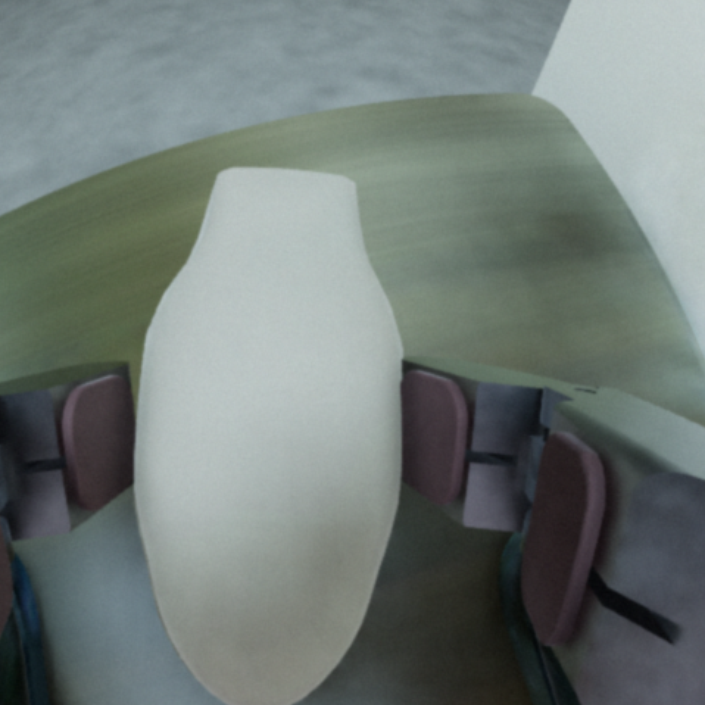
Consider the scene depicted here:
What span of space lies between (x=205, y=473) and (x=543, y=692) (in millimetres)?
178

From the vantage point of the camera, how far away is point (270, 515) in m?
0.108

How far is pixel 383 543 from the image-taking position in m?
0.125

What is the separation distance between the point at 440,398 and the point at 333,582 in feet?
0.159

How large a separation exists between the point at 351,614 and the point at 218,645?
0.032m

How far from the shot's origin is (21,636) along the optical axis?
0.169m

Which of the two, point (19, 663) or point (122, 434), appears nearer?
point (122, 434)

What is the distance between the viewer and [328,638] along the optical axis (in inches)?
4.20

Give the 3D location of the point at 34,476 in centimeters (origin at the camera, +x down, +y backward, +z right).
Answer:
(2.3, -9.5, -6.7)

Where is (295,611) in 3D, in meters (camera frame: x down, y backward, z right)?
(0.056, -0.103, -0.012)

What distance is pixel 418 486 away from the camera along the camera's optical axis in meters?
0.128

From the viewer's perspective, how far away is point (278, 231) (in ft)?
0.420

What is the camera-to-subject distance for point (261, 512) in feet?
0.354

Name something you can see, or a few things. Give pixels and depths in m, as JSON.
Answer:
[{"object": "beige shoe tree", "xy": [284, 471], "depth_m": 0.111}]

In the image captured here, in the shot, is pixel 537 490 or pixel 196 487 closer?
pixel 537 490

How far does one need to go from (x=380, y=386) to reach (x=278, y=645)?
6.5 cm

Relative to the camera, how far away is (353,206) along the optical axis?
14.0 cm

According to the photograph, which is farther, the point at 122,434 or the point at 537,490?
the point at 122,434
